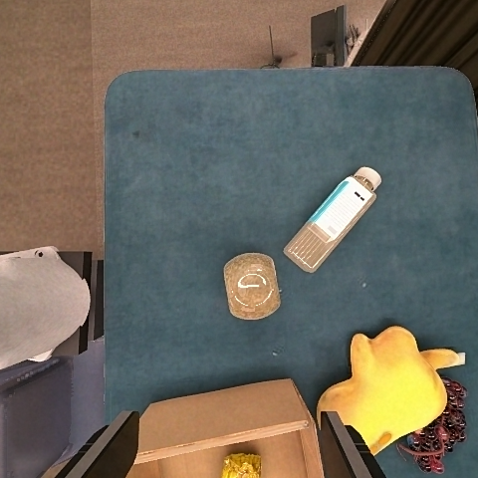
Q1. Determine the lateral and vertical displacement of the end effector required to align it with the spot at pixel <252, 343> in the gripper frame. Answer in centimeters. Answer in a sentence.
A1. You'd move 0.9 cm right and 7.0 cm down.

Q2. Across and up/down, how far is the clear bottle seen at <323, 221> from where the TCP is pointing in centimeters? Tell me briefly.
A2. Just 12.2 cm right and 13.6 cm up.

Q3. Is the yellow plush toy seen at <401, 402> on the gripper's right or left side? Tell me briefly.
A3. From what I can see, right.

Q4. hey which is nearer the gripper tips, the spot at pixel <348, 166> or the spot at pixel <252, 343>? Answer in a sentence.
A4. It's the spot at pixel <252, 343>.

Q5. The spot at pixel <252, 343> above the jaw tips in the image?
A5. Yes.

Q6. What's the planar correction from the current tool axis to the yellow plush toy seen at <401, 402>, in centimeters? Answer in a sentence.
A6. Move 21.3 cm right and 11.8 cm down.

